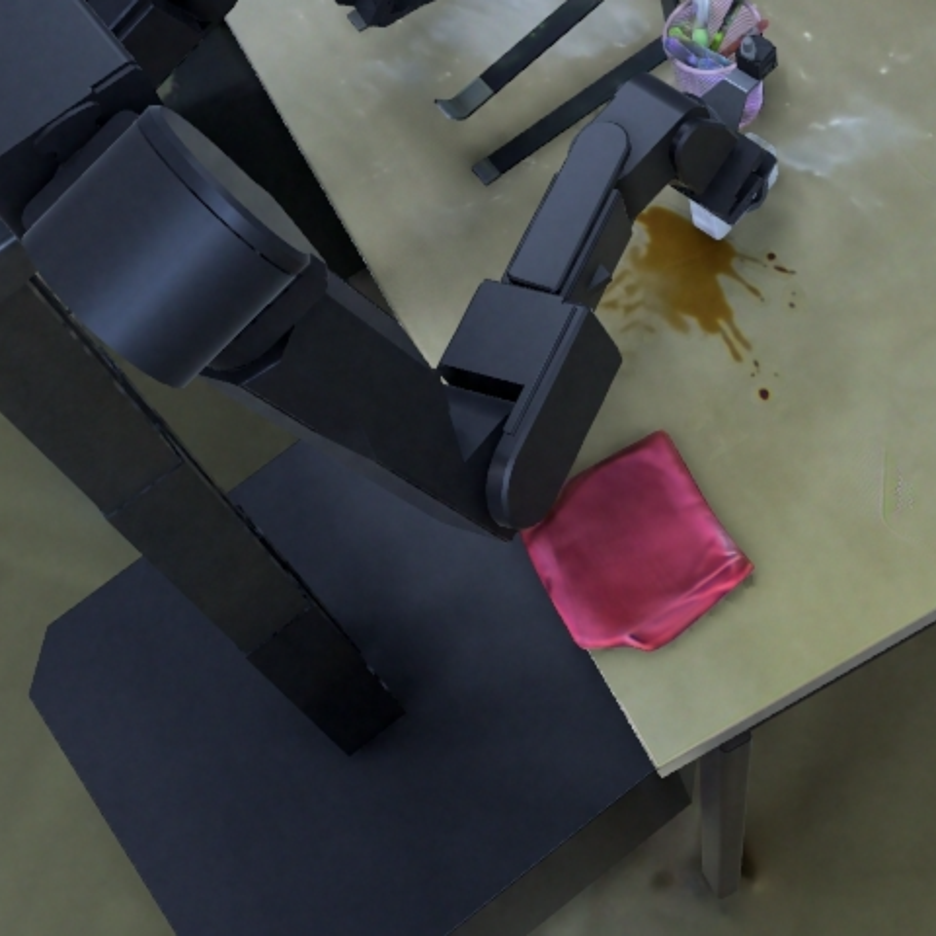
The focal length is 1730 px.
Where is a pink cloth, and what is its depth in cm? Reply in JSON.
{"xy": [652, 560], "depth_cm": 142.7}
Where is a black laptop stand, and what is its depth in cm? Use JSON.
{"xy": [646, 63], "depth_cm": 164.4}
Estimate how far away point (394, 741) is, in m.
1.938
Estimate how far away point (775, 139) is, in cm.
158.8
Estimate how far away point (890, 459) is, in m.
1.436
